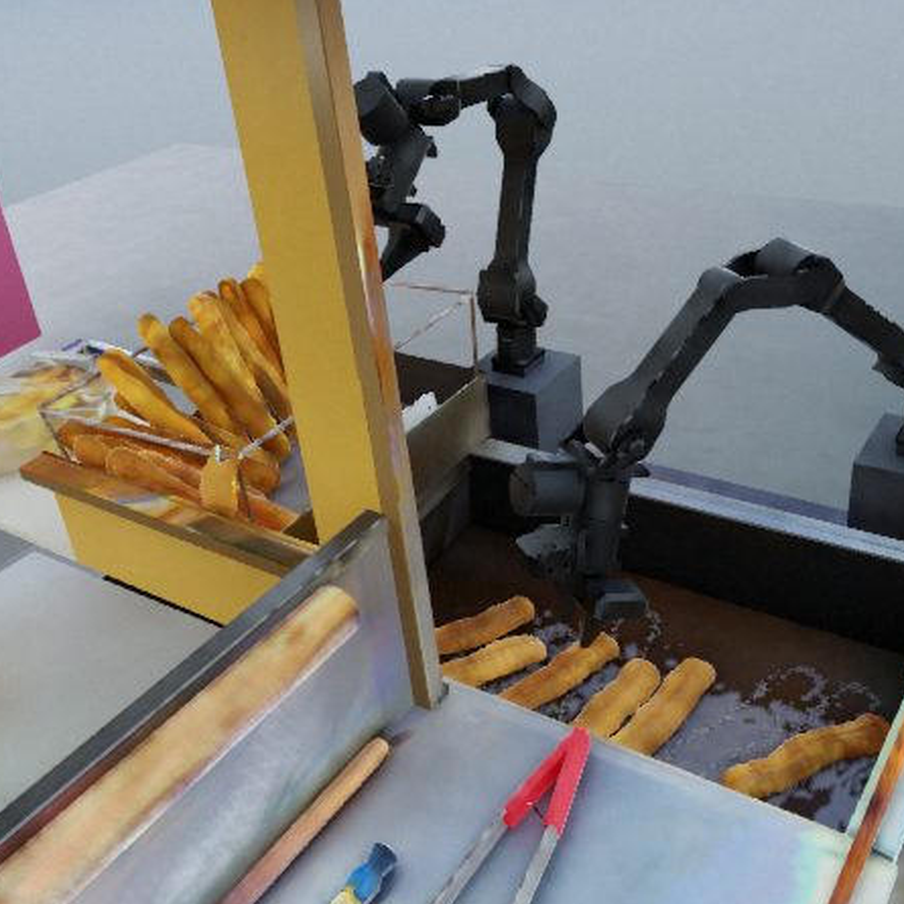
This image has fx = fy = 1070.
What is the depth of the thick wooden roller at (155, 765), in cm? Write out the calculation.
Actual size ≈ 4.7 cm
Endpoints: (138, 745), (182, 796)
Apparent size = √((182 - 138)² + (796 - 745)²) = 67 px
Distance from the camera = focal length × actual size / apparent size = 1070 × 4.7 / 67 = 75.1 cm
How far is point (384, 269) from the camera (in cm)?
125.2
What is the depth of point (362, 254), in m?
0.842
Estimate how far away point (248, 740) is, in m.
0.880
